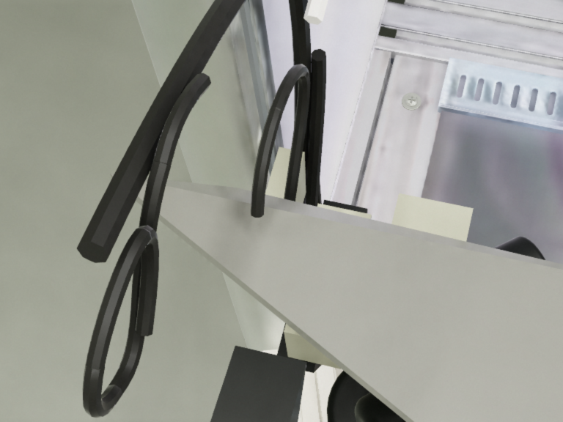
Can you tell how much farther the camera is from the surface at <495, 215> than from the surface at <182, 94>?
49.5 cm
Please report the distance between the lens and the surface at <504, 193>.
73.9 cm
Depth of the surface at <295, 135> from the viewer?
36.0 cm
What is the direct line distance between the surface at <309, 138> and the surface at <535, 193>?
34.4 cm
The surface at <323, 157> vs the surface at <309, 138>: is the first one farther from the camera? Write 1 for yes and 0 for no.
1
How far are the surface at <295, 135> and the surface at <323, 157> from each other?
31.4 cm
How far does the camera sit from the surface at <535, 193>?
73.7 cm
